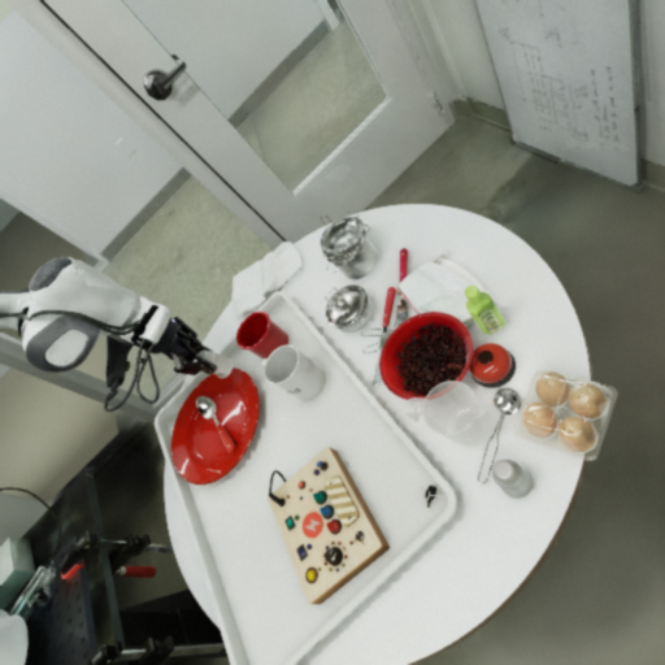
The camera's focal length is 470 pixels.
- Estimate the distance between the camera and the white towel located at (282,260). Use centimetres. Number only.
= 117
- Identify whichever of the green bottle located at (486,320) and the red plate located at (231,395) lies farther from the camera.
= red plate
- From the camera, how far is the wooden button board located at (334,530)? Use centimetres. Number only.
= 74
